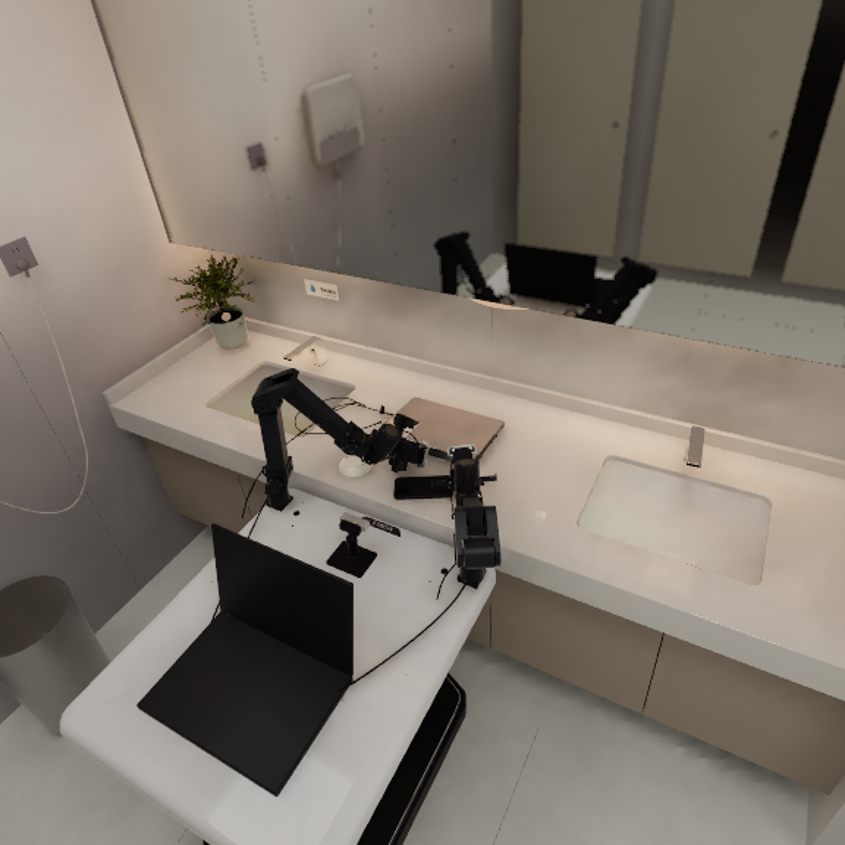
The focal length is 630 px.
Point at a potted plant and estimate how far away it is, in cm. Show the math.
Position in the image: (228, 335)
Edges: (202, 268), (242, 346)
Apparent size = √((242 − 202)² + (346 − 268)²) = 88 px
Actual size ≈ 32.3 cm
Depth = focal length × actual size ÷ apparent size = 630 × 32.3 ÷ 88 = 231.2 cm
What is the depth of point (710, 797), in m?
1.789
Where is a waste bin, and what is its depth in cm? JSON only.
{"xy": [55, 646], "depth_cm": 183.8}
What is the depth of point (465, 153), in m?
1.520
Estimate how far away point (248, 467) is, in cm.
194.4
